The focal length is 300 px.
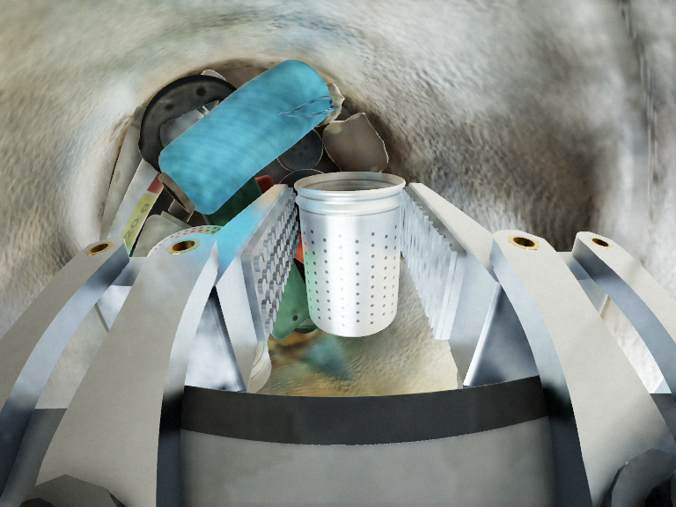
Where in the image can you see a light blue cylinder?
(251,128)

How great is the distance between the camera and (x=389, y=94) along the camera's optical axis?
0.09 meters

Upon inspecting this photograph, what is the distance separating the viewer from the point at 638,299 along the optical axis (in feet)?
0.09

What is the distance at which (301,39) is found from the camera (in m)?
0.07

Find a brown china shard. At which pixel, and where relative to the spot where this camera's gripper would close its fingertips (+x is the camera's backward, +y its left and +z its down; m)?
[346,146], offset (-0.010, 0.000, -0.029)

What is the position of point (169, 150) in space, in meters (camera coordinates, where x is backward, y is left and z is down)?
(-0.067, 0.044, -0.027)

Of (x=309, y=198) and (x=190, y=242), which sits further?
(x=309, y=198)

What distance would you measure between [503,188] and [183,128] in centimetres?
10.0

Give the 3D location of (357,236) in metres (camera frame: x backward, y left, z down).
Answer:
(-0.090, -0.006, -0.005)

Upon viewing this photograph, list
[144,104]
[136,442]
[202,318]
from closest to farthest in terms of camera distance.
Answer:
[136,442], [202,318], [144,104]

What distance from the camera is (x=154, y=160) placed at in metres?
0.08

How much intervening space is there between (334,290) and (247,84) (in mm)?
71

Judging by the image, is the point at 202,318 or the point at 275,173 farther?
the point at 275,173

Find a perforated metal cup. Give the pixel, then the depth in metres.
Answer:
(359, 293), 0.098 metres

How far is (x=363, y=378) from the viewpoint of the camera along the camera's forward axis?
11.4 cm

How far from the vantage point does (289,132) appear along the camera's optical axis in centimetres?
8.3

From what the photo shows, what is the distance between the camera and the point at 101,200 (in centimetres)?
9.4

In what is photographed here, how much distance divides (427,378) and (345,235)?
0.193ft

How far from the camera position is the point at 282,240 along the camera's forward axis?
3.07 inches

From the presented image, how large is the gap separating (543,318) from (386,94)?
88mm
